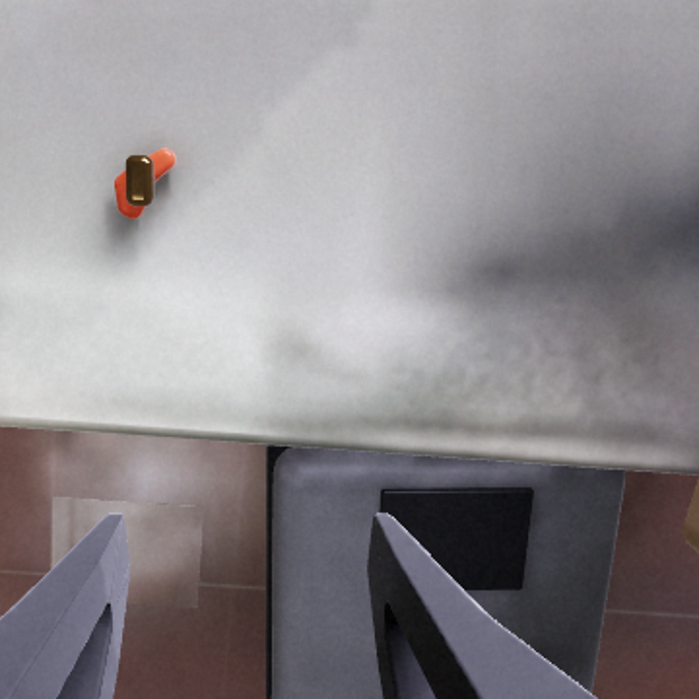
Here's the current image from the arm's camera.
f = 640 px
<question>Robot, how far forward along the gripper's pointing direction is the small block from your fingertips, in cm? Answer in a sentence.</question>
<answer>The forward offset of the small block from the gripper's fingertips along the gripper's axis is 9.4 cm.</answer>
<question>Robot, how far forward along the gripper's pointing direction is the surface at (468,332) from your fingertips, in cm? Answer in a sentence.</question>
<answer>The forward offset of the surface at (468,332) from the gripper's fingertips along the gripper's axis is 9.7 cm.</answer>
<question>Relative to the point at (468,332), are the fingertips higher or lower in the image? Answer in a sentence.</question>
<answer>The fingertips are lower in the image.</answer>
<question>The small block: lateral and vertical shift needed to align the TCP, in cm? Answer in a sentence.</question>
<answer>For the TCP to aim directly at the small block, the required in-plane correction is 3.1 cm to the left and 4.4 cm up.</answer>
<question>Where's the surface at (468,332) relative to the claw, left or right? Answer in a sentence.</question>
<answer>Relative to my fingers, the surface at (468,332) is on my right.</answer>
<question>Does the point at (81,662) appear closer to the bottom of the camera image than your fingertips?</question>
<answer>Yes.</answer>
